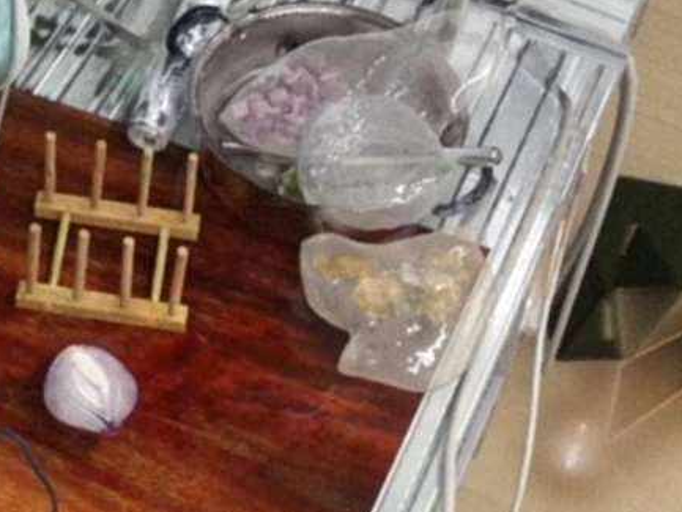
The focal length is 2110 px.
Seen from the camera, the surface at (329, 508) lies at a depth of 6.1 feet.
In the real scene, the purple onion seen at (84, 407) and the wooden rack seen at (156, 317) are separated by 0.5 feet, point to point.
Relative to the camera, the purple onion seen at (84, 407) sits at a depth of 6.1 feet.
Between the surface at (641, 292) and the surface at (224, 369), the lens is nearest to the surface at (224, 369).
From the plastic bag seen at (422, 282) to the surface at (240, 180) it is 0.7 feet.
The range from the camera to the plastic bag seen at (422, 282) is 6.4 feet.
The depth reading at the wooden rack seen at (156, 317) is 6.4 feet.
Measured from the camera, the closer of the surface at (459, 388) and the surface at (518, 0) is the surface at (459, 388).
